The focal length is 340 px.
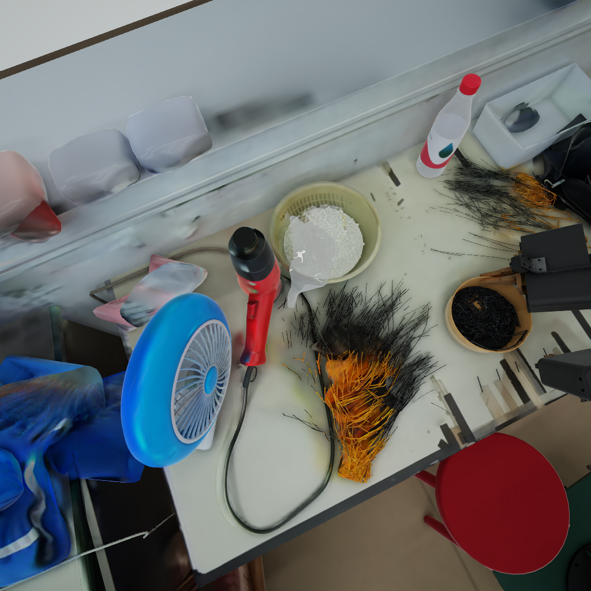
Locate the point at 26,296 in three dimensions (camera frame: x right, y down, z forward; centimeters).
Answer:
(-52.3, 0.3, 65.8)

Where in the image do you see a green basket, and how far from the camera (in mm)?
[295,205], 704 mm

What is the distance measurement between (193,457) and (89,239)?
428 millimetres

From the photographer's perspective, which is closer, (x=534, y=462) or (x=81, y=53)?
(x=81, y=53)

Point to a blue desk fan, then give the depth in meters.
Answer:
(161, 386), 0.416 meters

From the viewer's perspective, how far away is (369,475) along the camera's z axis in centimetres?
59.0

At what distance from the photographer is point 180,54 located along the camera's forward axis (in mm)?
603

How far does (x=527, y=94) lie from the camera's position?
0.759m

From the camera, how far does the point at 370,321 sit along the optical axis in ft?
2.177

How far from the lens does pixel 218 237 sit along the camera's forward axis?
74.6 cm

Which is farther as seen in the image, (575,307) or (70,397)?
(70,397)

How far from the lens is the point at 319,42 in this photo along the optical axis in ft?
1.956

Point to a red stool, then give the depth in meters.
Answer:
(508, 517), 0.823 meters

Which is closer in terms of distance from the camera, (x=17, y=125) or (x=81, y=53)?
(x=17, y=125)

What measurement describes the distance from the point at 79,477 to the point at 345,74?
857 millimetres

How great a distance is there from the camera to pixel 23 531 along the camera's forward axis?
54.4cm

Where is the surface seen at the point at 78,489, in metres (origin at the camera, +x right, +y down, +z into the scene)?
(-0.391, 0.350, 0.612)

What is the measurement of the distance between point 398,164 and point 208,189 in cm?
44.5

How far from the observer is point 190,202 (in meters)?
0.625

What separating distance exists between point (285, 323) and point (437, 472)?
0.598 metres

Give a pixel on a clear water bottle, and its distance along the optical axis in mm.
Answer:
[430,167], 725 mm

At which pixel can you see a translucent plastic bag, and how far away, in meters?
[305,242], 0.619 meters
